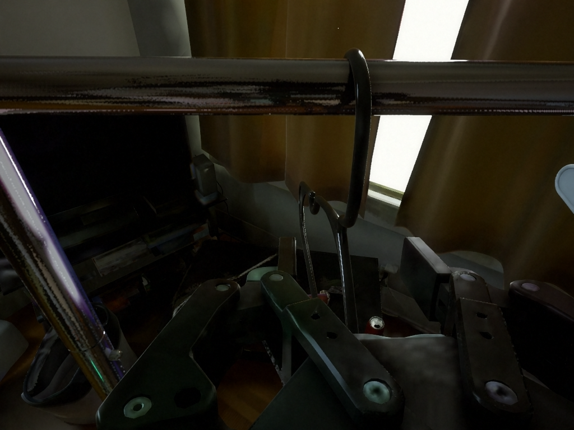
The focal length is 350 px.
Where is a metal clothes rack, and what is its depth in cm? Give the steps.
Pixel: (100, 85)
Endpoints: (177, 56), (177, 115)
Size in the image = 115 - 56 = 59 px
Physical size ≈ 2.3 cm
Depth = focal length × physical size / size in the image = 350 × 2.3 / 59 = 13.6 cm
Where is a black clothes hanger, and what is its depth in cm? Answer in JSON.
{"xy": [343, 253], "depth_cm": 19.5}
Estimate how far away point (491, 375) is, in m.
0.075
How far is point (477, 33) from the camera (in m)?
0.987
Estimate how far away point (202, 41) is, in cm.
155.8
